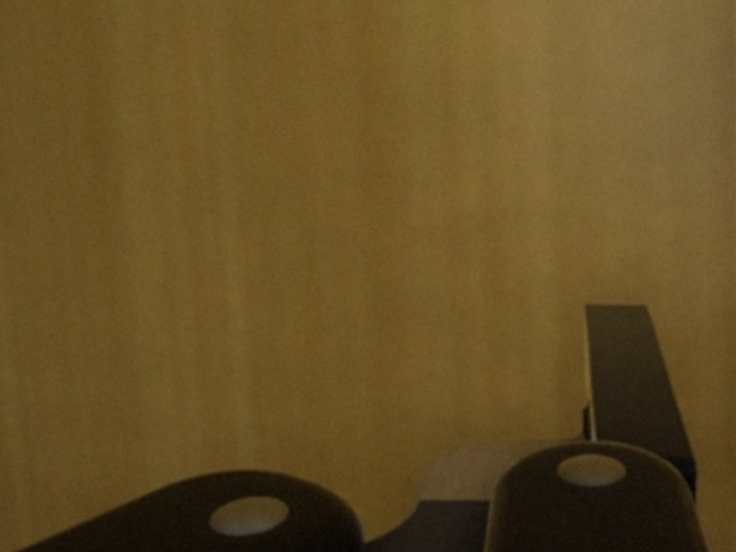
What distance separates the point at (291, 67) from the camera? No need to be exact. Write numbers in words.
seven inches
Does the point at (22, 47) sit beyond the 6 inches mark from the camera? True or false?
true
What is the distance between the camera and the point at (321, 187)? No need to be exact. Write numbers in words.
seven inches
How far is the point at (425, 541) to the point at (291, 67)? No need to be exact. Write numbers in words.
five inches
